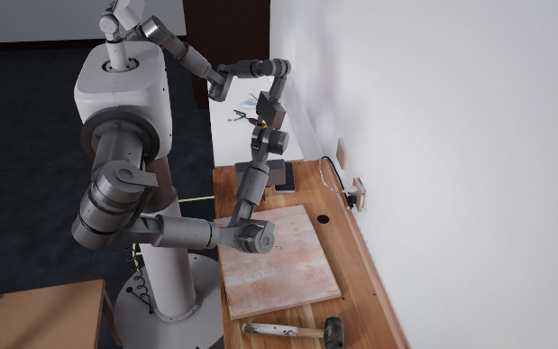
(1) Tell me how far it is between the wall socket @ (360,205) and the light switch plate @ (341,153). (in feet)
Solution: 0.8 ft
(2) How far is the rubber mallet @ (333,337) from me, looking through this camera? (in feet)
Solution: 3.5 ft
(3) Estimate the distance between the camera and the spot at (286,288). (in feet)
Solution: 4.0 ft
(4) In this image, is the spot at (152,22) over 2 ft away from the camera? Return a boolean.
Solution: True
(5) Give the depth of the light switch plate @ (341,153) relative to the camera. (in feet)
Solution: 5.1 ft
